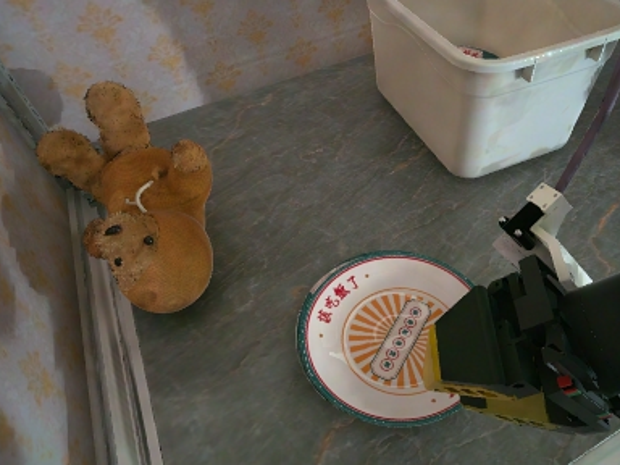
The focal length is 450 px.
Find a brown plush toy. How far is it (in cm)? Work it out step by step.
Position in the image: (149, 180)
Opposite edges: (85, 250), (193, 142)
Size in the image = √((193 - 85)² + (250 - 142)²) = 153 px
Real size ≈ 17.8 cm
Distance = focal length × real size / size in the image = 450 × 17.8 / 153 = 52.4 cm
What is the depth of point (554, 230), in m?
0.29
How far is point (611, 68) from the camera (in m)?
0.76
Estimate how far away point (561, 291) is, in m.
0.24
